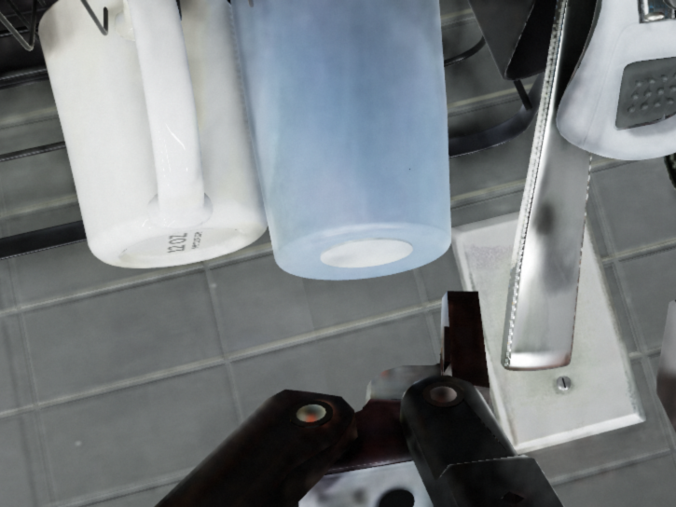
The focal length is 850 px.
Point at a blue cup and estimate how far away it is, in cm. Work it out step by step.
Location: (313, 100)
Endpoints: (251, 142), (447, 128)
Span in the image = √((447 - 251)² + (142 - 128)²) = 196 px
Physical span ≈ 7.8 cm
Depth = focal length × physical span / span in the image = 850 × 7.8 / 196 = 33.8 cm
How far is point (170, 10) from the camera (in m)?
0.290
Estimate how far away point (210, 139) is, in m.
0.327
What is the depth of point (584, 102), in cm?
16.4
